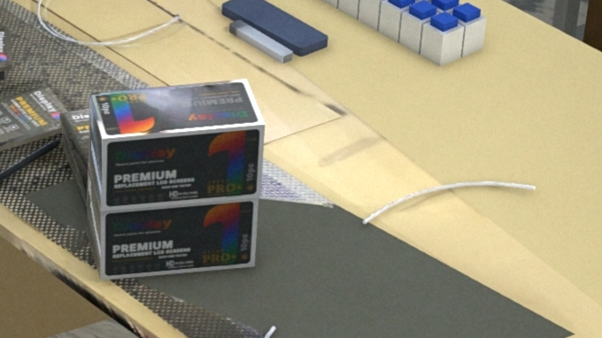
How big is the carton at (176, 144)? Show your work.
True size ≈ 20.7 cm
Edges: (88, 152), (263, 137)
Size in the image = √((263 − 88)² + (152 − 137)²) = 176 px
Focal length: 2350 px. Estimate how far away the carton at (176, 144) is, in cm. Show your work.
Depth = focal length × true size ÷ size in the image = 2350 × 20.7 ÷ 176 = 276.4 cm
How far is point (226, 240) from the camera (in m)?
2.781
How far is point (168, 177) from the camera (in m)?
2.709
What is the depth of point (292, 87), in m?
3.147
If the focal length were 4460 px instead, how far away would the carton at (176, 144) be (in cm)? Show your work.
Depth = focal length × true size ÷ size in the image = 4460 × 20.7 ÷ 176 = 524.6 cm
